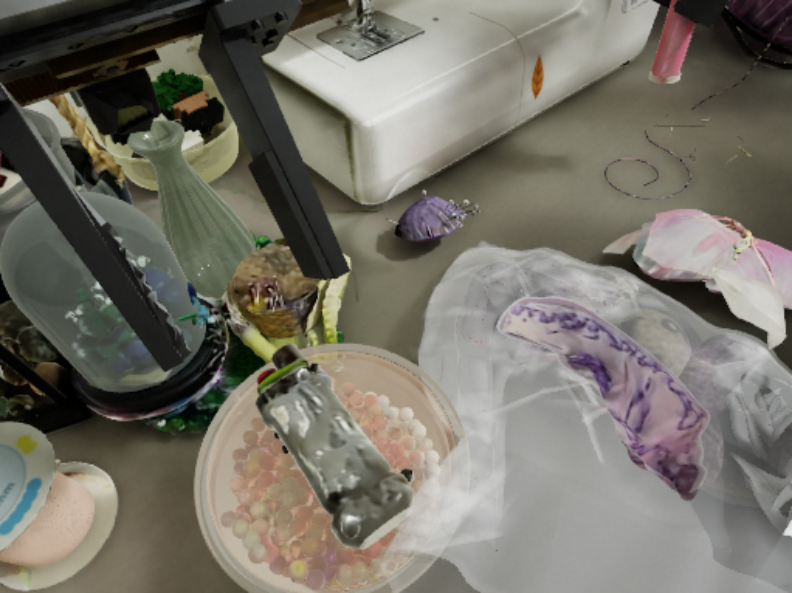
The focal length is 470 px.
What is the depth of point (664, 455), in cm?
18.8
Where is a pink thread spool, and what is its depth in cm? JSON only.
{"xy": [681, 30], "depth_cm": 32.5}
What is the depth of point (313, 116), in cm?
36.0
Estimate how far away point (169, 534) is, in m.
0.248
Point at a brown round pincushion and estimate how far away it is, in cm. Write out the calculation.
Position in the image: (273, 315)
Opposite edges: (250, 254), (306, 331)
Span in the image = √((306 − 250)² + (331 − 254)²) = 95 px
Real span ≈ 5.8 cm
Depth = focal length × real span ÷ span in the image = 470 × 5.8 ÷ 95 = 28.7 cm
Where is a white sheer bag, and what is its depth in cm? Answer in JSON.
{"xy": [605, 445], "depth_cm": 19.4}
